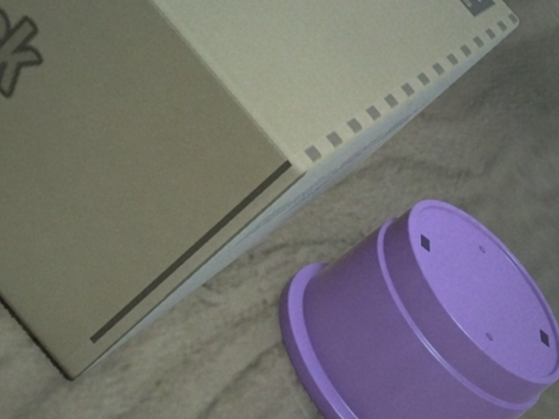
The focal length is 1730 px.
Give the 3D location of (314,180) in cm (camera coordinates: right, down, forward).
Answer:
(0.6, -0.5, 31.4)

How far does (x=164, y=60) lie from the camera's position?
0.276 metres

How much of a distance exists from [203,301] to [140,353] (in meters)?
0.030

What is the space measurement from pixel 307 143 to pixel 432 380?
84 millimetres

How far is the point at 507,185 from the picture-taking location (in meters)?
0.505

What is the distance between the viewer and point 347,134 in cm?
29.3

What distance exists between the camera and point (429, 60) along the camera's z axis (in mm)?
343

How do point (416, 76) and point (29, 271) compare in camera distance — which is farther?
point (416, 76)

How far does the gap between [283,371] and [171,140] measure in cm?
8.6

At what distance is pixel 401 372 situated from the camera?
1.135ft

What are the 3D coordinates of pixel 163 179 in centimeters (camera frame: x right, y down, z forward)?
(-1.9, -0.5, 28.2)

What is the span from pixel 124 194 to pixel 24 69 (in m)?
0.026

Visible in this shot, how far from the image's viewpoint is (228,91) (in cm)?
27.4

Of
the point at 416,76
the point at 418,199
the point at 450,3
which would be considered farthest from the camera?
the point at 418,199

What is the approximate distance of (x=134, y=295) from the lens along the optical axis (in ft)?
0.950

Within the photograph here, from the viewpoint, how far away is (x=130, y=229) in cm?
28.7

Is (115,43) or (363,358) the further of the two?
(363,358)

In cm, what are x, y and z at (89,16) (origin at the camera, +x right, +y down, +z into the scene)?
(-3.0, -3.1, 27.9)

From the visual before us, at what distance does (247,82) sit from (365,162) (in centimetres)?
16.9

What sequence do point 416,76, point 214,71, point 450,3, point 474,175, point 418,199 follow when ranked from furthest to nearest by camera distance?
point 474,175 → point 418,199 → point 450,3 → point 416,76 → point 214,71

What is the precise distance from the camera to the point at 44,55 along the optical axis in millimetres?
284

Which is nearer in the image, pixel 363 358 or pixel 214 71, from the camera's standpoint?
pixel 214 71

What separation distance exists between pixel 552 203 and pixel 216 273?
7.53 inches
